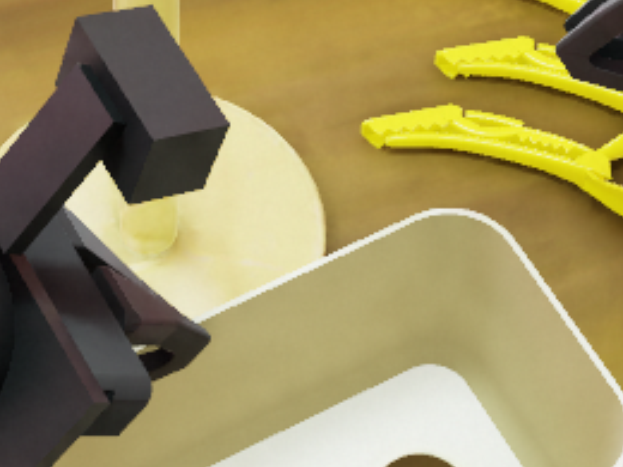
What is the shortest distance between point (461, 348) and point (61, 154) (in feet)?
0.783

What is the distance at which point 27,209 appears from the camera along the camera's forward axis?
50.9cm

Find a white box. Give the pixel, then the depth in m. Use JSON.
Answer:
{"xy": [449, 338], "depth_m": 0.705}

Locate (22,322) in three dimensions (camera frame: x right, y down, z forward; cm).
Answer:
(-7.5, 2.3, 52.8)

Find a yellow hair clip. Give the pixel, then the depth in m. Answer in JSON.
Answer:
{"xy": [516, 144], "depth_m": 0.807}

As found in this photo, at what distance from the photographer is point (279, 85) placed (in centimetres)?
82.2

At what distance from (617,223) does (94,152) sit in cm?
34.1

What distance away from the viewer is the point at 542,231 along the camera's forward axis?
78.9 centimetres

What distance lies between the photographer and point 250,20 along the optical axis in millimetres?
839

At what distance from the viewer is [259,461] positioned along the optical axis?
687 millimetres

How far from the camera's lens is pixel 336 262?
63.2 cm

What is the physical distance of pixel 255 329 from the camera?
2.097 ft

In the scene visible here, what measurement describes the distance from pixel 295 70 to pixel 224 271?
0.352 feet

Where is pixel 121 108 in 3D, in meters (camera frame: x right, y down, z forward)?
(-0.046, -0.030, 0.497)

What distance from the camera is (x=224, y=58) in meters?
0.828
